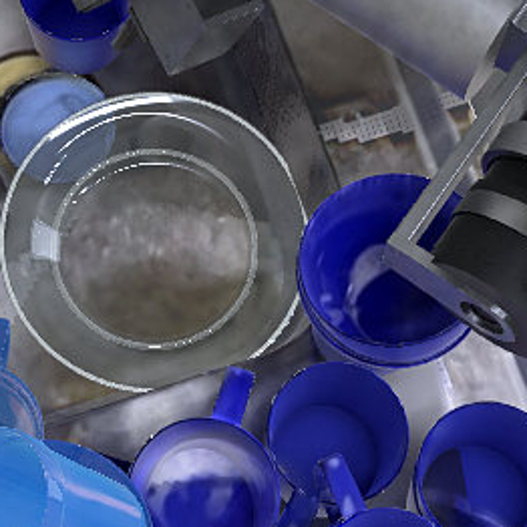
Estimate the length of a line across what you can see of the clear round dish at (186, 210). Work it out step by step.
True size ≈ 20.6 cm
Edges: (6, 285), (295, 189)
Size in the image = √((295 - 6)² + (285 - 189)²) = 305 px
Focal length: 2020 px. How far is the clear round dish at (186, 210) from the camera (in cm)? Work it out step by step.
Distance = focal length · true size / size in the image = 2020 · 20.6 / 305 = 136.4 cm
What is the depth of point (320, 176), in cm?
131.5
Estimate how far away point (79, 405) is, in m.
1.337
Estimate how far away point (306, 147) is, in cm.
132.9
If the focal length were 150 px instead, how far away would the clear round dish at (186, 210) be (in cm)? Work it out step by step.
Distance = focal length · true size / size in the image = 150 · 20.6 / 305 = 10.1 cm
